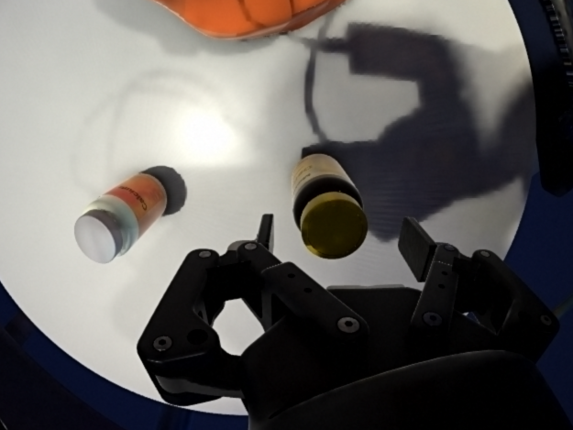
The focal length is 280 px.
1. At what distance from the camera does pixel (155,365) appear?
Around 2.4 inches.
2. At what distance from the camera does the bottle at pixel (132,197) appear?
Around 8.2 inches.
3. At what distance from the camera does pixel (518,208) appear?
Around 10.6 inches.
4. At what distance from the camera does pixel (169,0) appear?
Around 5.8 inches.
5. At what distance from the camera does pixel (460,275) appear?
Around 3.5 inches.
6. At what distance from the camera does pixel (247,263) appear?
Around 4.1 inches.
